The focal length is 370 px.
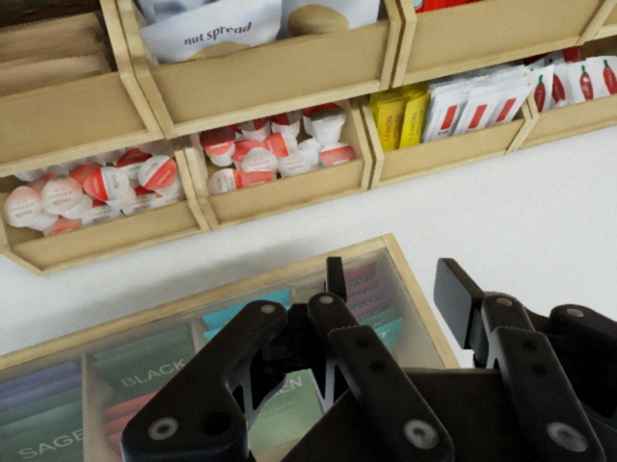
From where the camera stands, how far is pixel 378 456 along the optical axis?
6.8cm

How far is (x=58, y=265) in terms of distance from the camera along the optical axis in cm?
34.6

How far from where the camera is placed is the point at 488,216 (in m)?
0.373

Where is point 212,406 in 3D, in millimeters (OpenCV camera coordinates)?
(-20, 36, 77)

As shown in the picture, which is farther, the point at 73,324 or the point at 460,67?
the point at 73,324

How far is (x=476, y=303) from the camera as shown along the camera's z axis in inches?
4.99

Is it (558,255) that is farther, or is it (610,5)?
(558,255)

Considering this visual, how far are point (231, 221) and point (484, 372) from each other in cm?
30.1

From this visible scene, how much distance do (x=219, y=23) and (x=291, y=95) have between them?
0.257 feet

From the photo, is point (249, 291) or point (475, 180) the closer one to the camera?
point (249, 291)

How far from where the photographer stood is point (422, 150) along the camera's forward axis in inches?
14.17

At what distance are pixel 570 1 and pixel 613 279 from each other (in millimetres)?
239

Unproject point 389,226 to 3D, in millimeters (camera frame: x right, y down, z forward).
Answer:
(81, -4, 369)

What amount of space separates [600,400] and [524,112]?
33.3 centimetres

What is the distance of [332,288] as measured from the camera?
132 mm

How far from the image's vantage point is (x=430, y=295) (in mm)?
333

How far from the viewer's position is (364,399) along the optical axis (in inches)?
2.95
